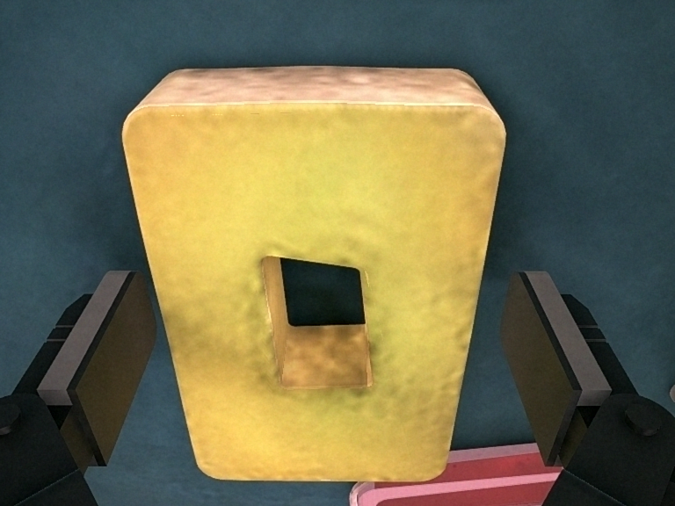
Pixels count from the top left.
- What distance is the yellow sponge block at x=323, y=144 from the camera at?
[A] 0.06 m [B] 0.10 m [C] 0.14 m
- [B] 0.10 m
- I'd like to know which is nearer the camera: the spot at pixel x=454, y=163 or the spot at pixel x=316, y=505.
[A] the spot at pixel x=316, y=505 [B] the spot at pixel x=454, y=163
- [B] the spot at pixel x=454, y=163
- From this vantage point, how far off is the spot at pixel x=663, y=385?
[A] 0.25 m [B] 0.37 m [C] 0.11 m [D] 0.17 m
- [D] 0.17 m
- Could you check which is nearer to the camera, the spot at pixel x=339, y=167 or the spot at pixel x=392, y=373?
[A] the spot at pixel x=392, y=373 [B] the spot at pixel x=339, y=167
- [B] the spot at pixel x=339, y=167
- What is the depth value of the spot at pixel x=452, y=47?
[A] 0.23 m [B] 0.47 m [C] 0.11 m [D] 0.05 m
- [C] 0.11 m
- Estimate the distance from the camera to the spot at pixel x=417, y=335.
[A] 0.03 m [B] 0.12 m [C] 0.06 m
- [B] 0.12 m
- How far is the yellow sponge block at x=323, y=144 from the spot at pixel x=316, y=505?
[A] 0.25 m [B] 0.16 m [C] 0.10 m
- [B] 0.16 m
